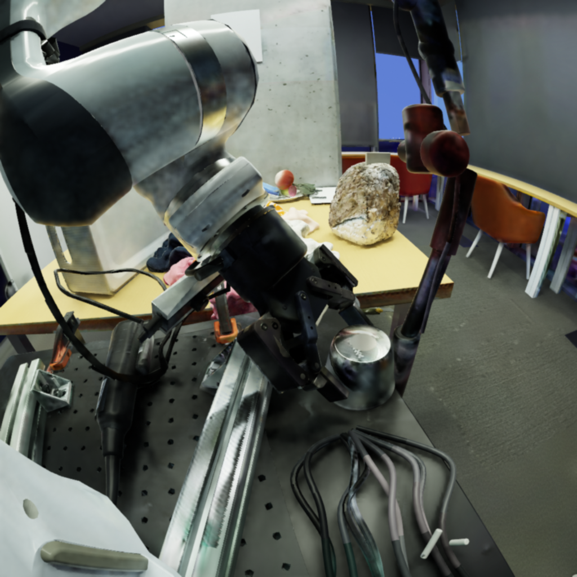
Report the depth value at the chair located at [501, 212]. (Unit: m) Approx. 1.526 meters.
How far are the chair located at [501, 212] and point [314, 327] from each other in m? Approx. 2.041 meters.
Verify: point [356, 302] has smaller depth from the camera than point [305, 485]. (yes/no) No.
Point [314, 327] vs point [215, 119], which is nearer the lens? Point [215, 119].
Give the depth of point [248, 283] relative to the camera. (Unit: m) Approx. 0.219 meters.
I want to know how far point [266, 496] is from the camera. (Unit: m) Approx. 0.173 meters.
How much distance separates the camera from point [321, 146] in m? Approx. 1.168 meters.
